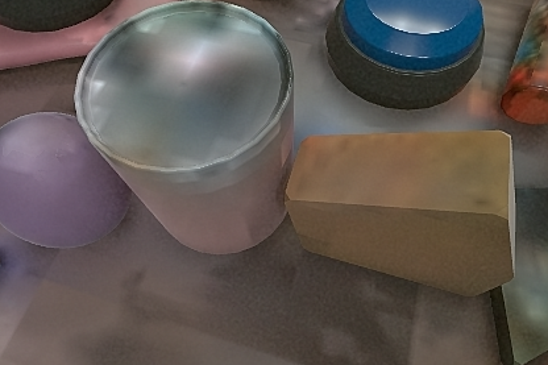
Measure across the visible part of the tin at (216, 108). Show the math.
Actual span ≈ 6.2 cm
Edges: (129, 185), (286, 48)
Apparent span = √((286 - 129)² + (185 - 48)²) = 208 px
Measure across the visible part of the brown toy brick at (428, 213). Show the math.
Actual span ≈ 6.7 cm
Edges: (288, 213), (515, 213)
Apparent span = 515 - 288 = 227 px
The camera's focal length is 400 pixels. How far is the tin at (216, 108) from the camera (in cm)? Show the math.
Depth = focal length · actual span / apparent span = 400 · 6.2 / 208 = 11.9 cm
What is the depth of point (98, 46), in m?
0.124
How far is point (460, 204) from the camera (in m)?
0.103
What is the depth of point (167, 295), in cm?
16.8
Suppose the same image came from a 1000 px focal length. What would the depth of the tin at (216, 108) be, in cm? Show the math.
Depth = focal length · actual span / apparent span = 1000 · 6.2 / 208 = 29.8 cm
